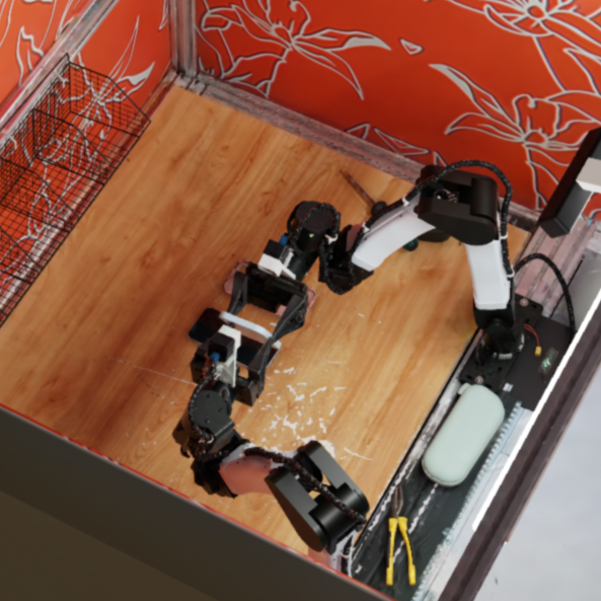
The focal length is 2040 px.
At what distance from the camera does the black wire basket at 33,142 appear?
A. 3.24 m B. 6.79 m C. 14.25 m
A.
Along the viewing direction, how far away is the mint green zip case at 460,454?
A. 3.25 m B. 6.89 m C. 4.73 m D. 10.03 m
A.
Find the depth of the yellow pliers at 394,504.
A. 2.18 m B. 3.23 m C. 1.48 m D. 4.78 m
B.
